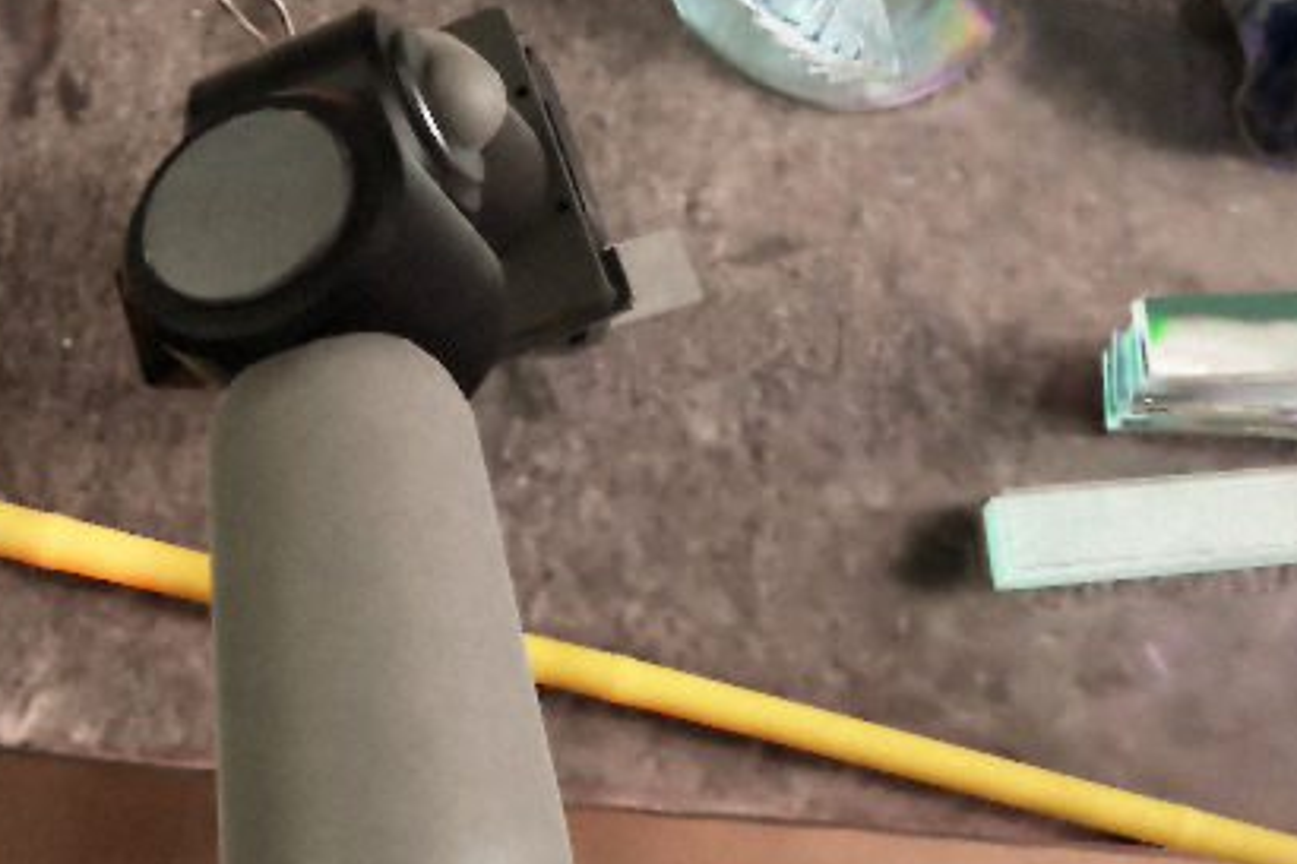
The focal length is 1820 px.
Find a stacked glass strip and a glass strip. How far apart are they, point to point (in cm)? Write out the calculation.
Stacked glass strip: at (1232, 352), depth ≈ 63.6 cm
Glass strip: at (1159, 504), depth ≈ 63.7 cm
Offset across the image ≈ 5.9 cm
Depth offset = 63.7 - 63.6 = 0.1 cm
Total distance = sqrt(offset across the image^2 + depth offset^2) = sqrt(5.9^2 + 0.1^2) = 5.9 cm
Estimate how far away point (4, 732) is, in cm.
58.0
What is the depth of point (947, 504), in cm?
64.8
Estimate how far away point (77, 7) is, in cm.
66.8
